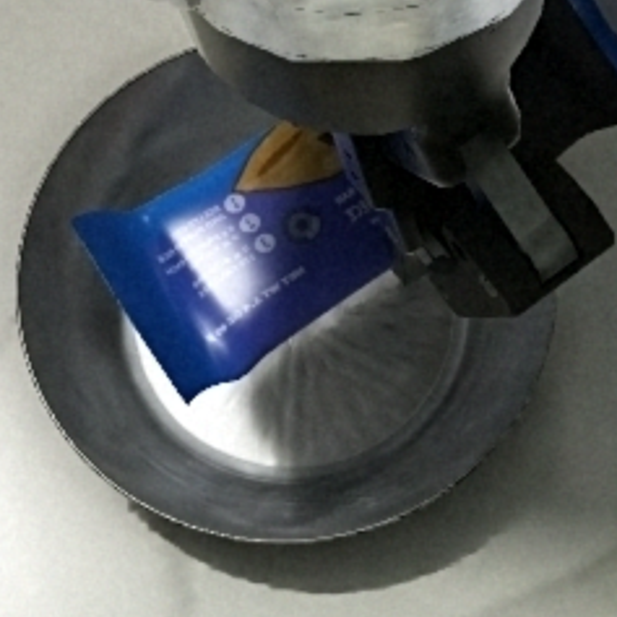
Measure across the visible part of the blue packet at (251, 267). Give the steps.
Physical size ≈ 4.4 cm
Opposite edges: (199, 174), (291, 337)
Size in pixels = sqrt((291 - 199)^2 + (337 - 174)^2) = 187 px
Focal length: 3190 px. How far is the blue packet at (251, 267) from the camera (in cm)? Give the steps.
Depth = focal length * physical size / size in pixels = 3190 * 4.4 / 187 = 75.1 cm
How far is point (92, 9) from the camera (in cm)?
83.7
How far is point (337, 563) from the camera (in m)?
0.796
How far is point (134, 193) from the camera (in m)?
0.814
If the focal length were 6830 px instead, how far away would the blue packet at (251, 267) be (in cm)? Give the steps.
Depth = focal length * physical size / size in pixels = 6830 * 4.4 / 187 = 160.7 cm
